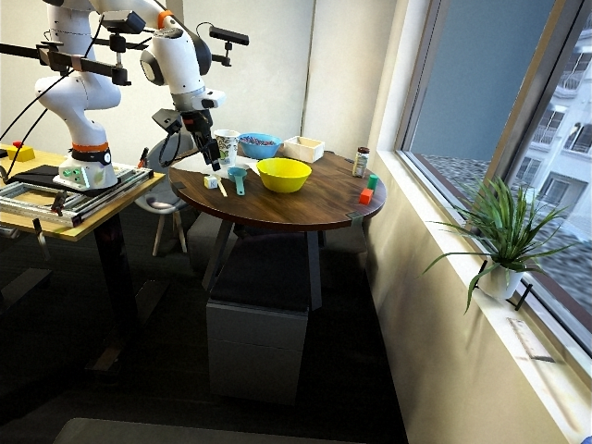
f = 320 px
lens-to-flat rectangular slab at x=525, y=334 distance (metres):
0.85
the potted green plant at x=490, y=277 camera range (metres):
0.93
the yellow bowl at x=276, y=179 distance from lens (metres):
0.94
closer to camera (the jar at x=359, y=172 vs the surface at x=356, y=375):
jar at x=359, y=172
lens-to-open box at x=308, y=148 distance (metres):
1.26
